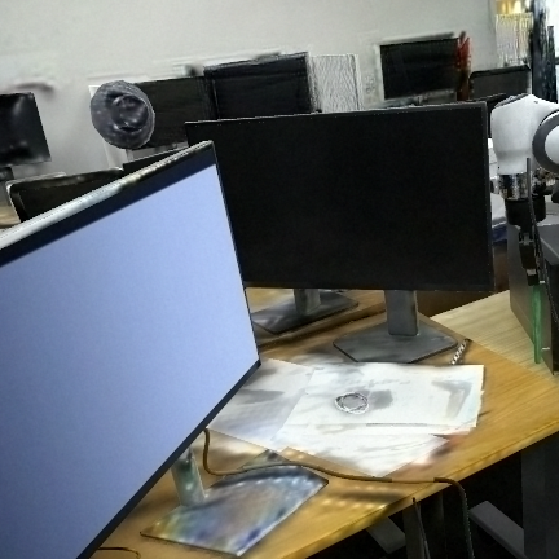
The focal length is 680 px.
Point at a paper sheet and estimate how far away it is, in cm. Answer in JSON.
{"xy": [447, 404], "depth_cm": 120.7}
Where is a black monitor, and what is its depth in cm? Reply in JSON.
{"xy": [328, 174], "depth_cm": 129.9}
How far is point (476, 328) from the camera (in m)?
1.671
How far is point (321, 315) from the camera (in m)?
1.610
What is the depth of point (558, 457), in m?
1.550
